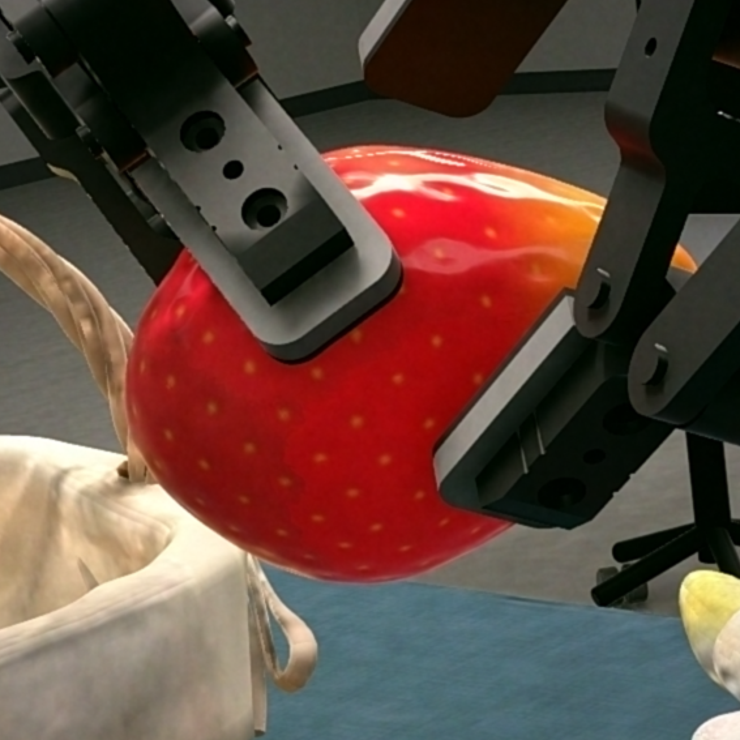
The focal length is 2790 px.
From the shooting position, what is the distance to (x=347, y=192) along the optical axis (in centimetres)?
37.6

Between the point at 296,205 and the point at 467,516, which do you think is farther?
the point at 467,516

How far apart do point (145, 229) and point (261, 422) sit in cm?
8.4

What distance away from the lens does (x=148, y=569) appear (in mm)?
632

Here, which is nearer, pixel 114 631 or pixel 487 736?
pixel 114 631

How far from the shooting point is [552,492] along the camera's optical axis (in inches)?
14.45

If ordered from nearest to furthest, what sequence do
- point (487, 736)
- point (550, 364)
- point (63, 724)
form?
point (550, 364) → point (63, 724) → point (487, 736)

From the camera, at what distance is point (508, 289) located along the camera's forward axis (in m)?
0.385

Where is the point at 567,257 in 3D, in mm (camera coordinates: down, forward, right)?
(-16, 392, 28)

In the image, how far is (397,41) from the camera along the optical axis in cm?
42.0

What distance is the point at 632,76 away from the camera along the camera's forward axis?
340mm

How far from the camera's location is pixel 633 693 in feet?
2.983

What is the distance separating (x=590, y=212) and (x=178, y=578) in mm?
246

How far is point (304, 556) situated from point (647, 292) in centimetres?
7.8

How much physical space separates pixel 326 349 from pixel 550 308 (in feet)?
0.112

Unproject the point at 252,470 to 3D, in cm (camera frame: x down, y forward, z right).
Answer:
(1.4, 38.2, -1.6)

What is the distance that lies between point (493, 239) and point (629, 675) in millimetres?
559

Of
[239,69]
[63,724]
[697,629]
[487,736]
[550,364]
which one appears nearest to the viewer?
[550,364]

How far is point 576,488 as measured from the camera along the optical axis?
1.204 feet

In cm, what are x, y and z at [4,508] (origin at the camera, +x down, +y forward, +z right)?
(3.8, 76.3, -10.0)

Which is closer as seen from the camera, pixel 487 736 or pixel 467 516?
pixel 467 516

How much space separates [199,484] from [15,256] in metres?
0.324

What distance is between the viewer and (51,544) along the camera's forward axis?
751mm
